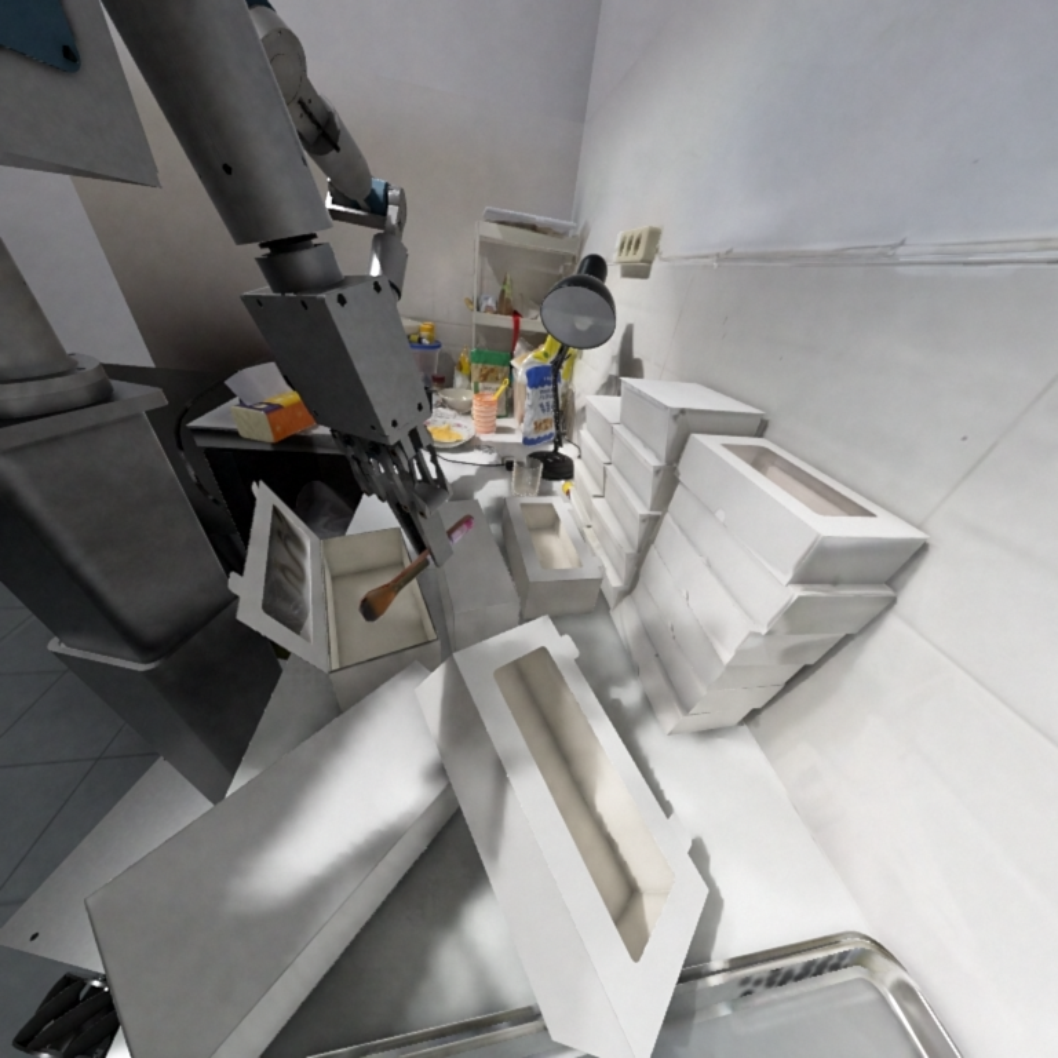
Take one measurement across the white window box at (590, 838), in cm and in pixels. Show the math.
Real size ≈ 15.0 cm
Endpoints: (489, 879), (662, 810)
Apparent size = √((662 − 489)² + (879 − 810)²) = 186 px
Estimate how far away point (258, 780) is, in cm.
28.4
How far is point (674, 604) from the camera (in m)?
0.453
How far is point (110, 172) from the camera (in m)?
0.281
